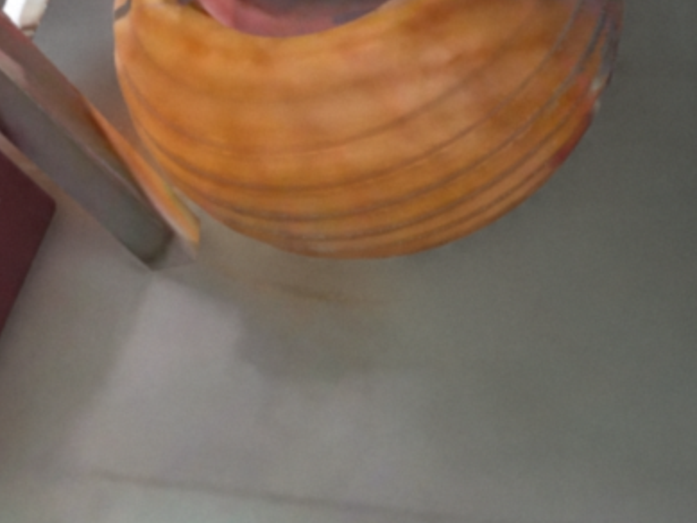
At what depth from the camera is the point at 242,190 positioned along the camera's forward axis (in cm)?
70.3

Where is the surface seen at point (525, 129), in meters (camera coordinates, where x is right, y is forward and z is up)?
(0.102, 0.673, 0.076)

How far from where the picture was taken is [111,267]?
0.874 meters

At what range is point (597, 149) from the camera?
2.537ft

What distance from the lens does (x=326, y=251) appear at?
72.6cm

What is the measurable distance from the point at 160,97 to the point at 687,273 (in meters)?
0.331

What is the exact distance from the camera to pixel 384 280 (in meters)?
0.785

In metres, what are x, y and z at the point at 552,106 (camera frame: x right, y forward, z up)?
(0.118, 0.676, 0.090)

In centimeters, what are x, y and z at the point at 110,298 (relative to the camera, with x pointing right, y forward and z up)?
(-16.4, 86.1, -2.6)

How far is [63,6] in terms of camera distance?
1.030m

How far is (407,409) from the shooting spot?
2.408ft

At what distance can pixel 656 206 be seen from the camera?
28.99 inches

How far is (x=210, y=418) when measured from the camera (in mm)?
784
